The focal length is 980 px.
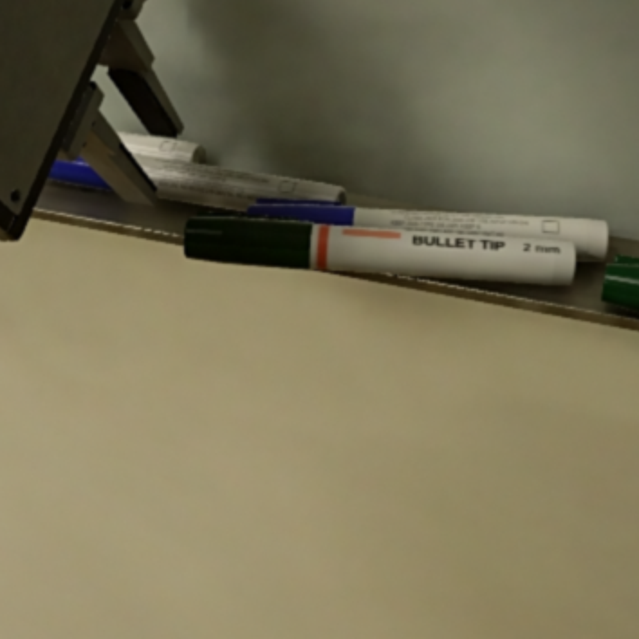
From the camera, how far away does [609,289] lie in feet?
1.102

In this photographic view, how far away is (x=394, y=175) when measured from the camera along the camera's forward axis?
0.403 meters

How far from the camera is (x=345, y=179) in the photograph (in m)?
0.413

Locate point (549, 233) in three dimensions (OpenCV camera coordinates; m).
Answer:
(0.086, -0.032, 0.359)

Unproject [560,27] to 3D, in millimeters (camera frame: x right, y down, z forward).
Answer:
(86, -104, 339)

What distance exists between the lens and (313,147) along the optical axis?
1.343ft

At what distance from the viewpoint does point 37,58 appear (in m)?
0.281

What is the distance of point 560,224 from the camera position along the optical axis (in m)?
0.360

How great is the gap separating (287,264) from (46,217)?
115mm

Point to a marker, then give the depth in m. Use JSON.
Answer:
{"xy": [540, 268], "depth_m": 0.347}

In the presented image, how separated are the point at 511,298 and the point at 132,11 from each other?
6.48 inches

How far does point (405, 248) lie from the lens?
0.351 meters

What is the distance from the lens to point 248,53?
15.49 inches

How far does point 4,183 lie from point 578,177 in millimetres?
211
